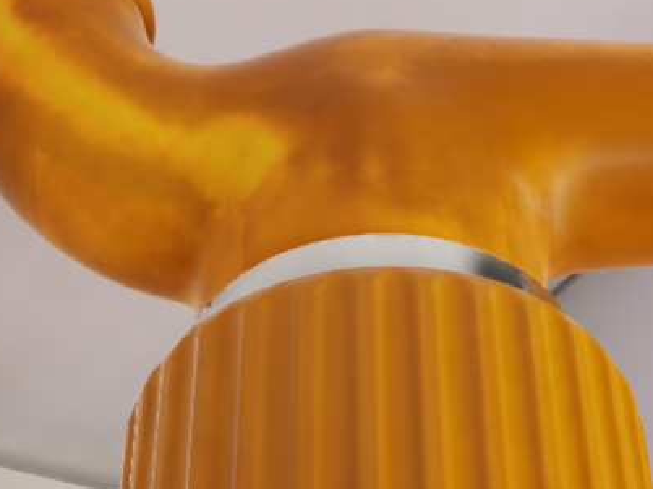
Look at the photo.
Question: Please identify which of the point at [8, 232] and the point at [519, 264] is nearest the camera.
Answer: The point at [519, 264].

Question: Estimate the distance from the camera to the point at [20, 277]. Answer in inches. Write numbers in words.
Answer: Twenty-seven inches.

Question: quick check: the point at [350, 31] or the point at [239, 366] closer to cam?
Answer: The point at [239, 366].

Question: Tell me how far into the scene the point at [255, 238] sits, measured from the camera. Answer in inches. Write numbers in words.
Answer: Six inches.

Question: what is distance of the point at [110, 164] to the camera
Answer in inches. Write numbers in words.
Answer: Six inches.

